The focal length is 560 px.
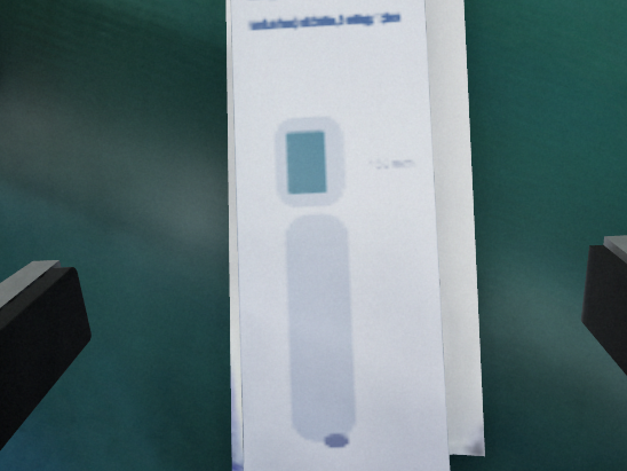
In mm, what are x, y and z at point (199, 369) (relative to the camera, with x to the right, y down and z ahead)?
(-38, 44, 187)

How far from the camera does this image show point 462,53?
0.608 ft

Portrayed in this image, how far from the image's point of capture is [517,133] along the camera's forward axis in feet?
0.61

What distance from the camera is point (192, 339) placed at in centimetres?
18.7

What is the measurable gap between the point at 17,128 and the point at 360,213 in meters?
0.13

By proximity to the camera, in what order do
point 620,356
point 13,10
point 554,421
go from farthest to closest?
point 13,10 > point 554,421 > point 620,356

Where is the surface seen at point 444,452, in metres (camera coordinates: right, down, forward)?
(0.031, 0.051, 0.132)

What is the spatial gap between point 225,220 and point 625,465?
15.2cm

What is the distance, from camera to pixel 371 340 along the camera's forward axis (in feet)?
0.44

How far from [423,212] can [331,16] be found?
0.06m

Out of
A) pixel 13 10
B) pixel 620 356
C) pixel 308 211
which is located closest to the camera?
pixel 620 356

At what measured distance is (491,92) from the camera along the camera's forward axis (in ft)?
0.61

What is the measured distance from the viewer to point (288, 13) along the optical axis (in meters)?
0.14

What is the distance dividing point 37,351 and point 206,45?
14.6cm

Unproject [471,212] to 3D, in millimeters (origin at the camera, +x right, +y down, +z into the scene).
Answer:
(52, -8, 181)

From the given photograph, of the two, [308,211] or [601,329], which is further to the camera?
[308,211]

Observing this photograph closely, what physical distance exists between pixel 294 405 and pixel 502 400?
80mm

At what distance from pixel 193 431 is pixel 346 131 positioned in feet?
0.37

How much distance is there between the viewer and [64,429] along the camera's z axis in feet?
0.62

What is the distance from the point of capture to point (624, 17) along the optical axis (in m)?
0.19

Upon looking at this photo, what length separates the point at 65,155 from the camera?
195mm

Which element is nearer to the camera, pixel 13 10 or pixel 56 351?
pixel 56 351

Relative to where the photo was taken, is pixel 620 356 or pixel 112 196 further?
pixel 112 196
